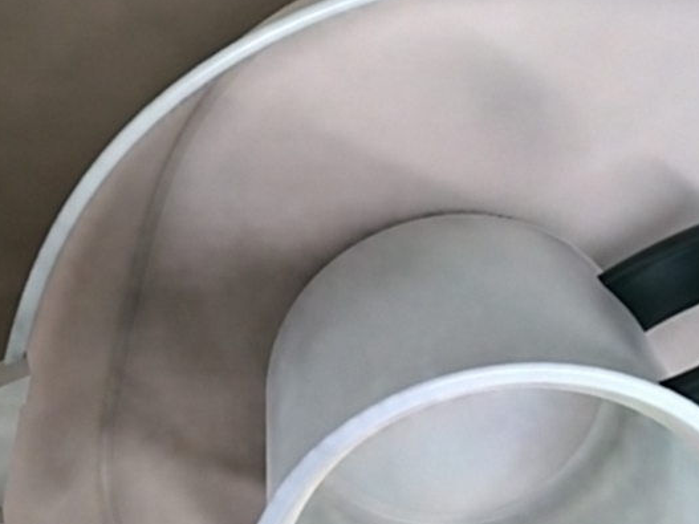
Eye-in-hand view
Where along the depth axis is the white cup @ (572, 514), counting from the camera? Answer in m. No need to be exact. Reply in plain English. The white cup @ (572, 514) has a depth from the camera of 0.28 m.
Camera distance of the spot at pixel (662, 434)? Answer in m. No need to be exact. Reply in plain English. The spot at pixel (662, 434) has a depth from the camera of 0.25 m.
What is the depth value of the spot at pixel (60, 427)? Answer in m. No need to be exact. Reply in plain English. The camera sees the spot at pixel (60, 427) at a depth of 0.24 m.
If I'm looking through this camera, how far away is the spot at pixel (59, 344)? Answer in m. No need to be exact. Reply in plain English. From the viewpoint of this photo, the spot at pixel (59, 344) is 0.23 m away.
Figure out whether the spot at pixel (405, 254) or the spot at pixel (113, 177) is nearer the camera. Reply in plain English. Between the spot at pixel (113, 177) and the spot at pixel (405, 254), the one closer to the camera is the spot at pixel (113, 177).
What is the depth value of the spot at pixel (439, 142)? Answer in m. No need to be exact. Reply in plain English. By my estimate, the spot at pixel (439, 142) is 0.26 m from the camera.
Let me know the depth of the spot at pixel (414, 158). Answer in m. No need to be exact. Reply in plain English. The spot at pixel (414, 158) sits 0.26 m from the camera.
